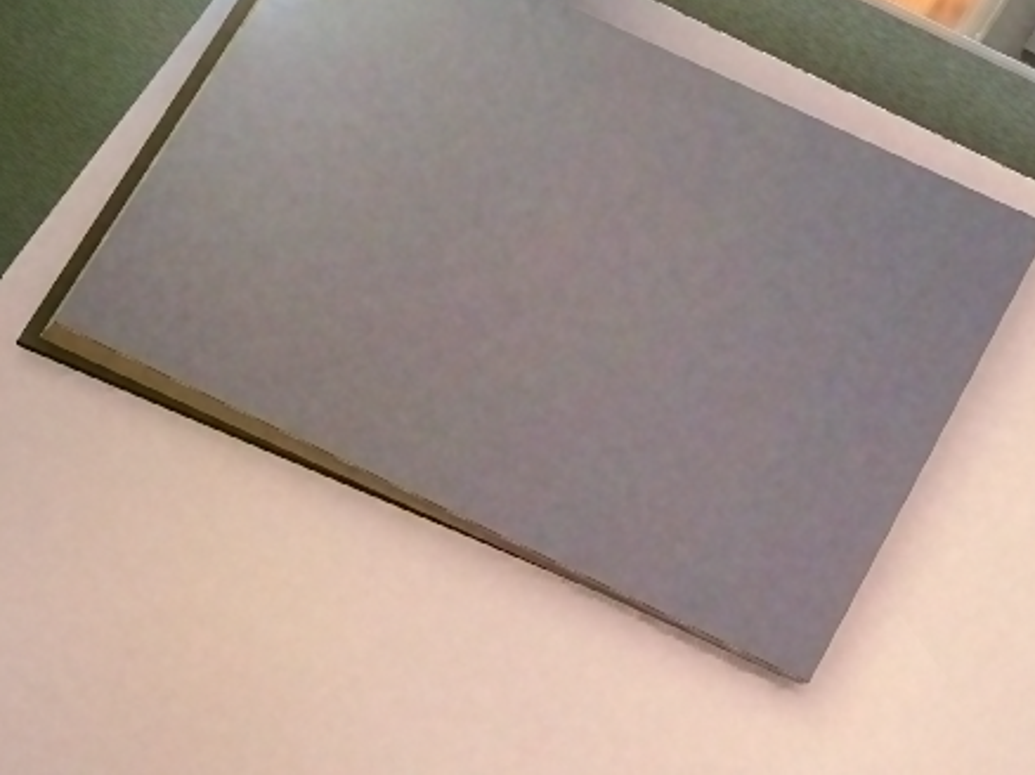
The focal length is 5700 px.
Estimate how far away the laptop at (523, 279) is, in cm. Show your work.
True size ≈ 30.7 cm
Edge pixels: (162, 115), (926, 463)
Size in the image = √((926 - 162)² + (463 - 115)²) = 840 px
Distance = focal length × true size / size in the image = 5700 × 30.7 / 840 = 208.3 cm
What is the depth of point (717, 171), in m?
2.06
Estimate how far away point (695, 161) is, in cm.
206.0
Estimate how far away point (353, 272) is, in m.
2.02
